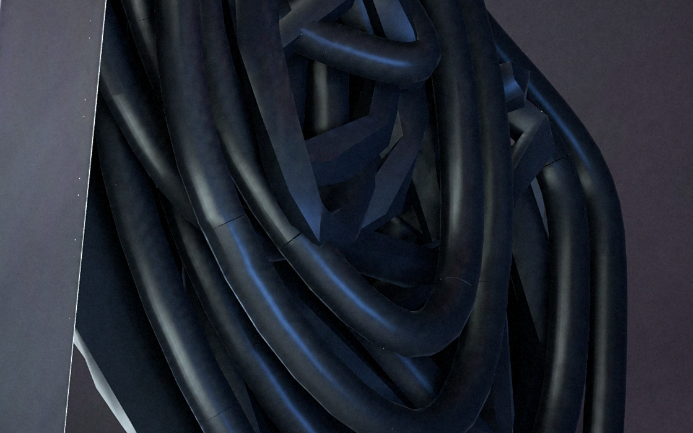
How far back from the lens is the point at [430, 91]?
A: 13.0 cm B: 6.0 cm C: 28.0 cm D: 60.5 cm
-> D
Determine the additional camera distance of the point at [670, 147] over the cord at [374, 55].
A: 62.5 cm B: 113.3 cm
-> B
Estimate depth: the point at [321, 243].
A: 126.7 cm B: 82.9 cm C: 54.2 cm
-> C
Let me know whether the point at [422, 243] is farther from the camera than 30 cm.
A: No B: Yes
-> B
